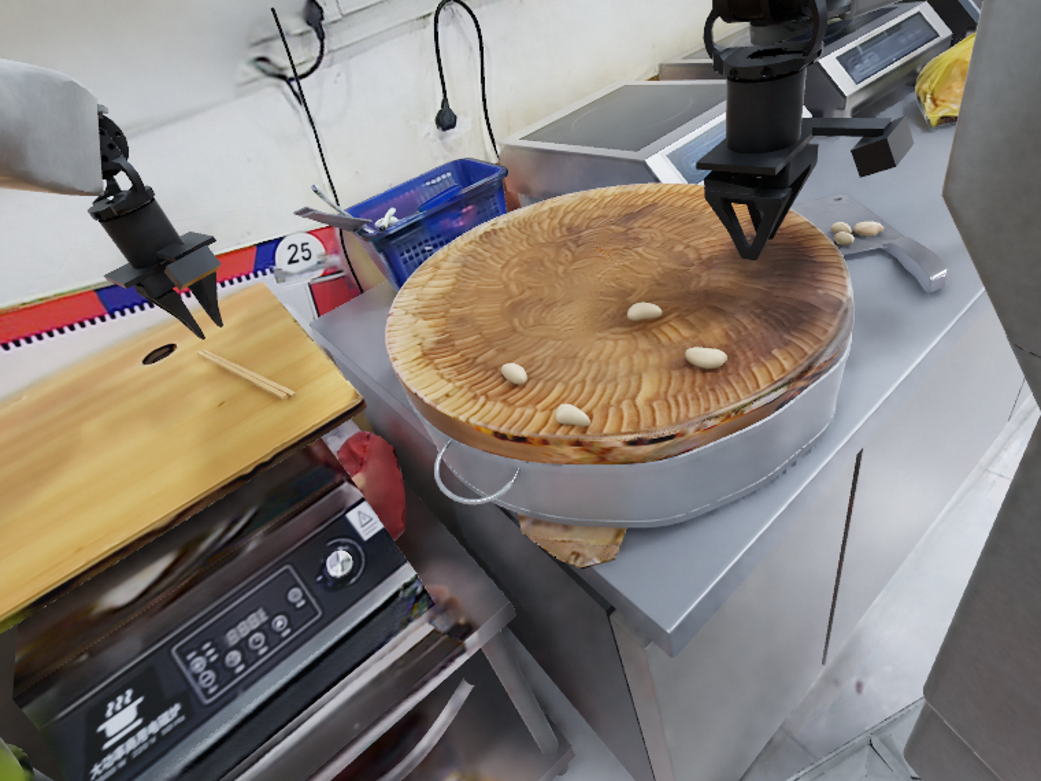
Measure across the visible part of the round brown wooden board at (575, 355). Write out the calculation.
True size ≈ 42.0 cm
Edge pixels: (387, 355), (848, 355)
Size in the image = 848 − 387 = 461 px
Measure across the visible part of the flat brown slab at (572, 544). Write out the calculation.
True size ≈ 8.6 cm
Edge pixels: (527, 538), (618, 550)
Size in the image = √((618 − 527)² + (550 − 538)²) = 92 px
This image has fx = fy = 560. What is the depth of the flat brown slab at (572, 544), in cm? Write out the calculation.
Distance from the camera = focal length × true size / size in the image = 560 × 8.6 / 92 = 52.3 cm
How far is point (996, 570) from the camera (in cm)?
27.7
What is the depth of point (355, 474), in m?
0.904
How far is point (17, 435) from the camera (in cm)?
73.4
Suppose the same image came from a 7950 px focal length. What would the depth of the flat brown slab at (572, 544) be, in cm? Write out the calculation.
Distance from the camera = focal length × true size / size in the image = 7950 × 8.6 / 92 = 743.2 cm
